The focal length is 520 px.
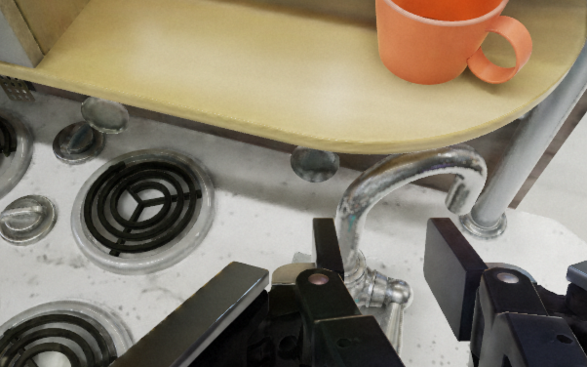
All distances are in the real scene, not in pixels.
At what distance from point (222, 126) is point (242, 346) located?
15.4cm

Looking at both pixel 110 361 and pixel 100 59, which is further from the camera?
pixel 110 361

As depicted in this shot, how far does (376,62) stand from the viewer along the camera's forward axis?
258 mm

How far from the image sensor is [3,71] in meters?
0.27

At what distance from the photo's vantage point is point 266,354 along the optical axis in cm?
12.1

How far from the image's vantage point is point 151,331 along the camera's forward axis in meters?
0.10

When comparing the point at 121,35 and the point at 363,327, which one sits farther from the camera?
the point at 121,35

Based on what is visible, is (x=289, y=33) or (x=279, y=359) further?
(x=289, y=33)

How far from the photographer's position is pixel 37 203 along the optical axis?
0.49m

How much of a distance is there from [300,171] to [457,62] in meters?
0.22

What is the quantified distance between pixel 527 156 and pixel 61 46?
31.4 centimetres

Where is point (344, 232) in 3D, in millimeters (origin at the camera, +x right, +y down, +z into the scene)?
(33, 31, 330)

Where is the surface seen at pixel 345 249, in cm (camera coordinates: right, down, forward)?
(3.5, 4.4, 34.8)

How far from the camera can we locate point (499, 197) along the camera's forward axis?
43.1 centimetres

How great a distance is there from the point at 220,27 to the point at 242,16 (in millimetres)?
14

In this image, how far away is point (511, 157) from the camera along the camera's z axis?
39.0 cm

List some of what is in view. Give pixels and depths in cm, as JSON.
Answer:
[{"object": "tap lever", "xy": [383, 290], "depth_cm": 39.6}, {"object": "orange cup", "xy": [429, 37], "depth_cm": 21.7}, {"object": "faucet", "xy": [473, 170], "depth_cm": 30.7}, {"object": "hob knob", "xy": [72, 143], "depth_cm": 52.5}]

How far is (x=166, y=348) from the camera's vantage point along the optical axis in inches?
3.60
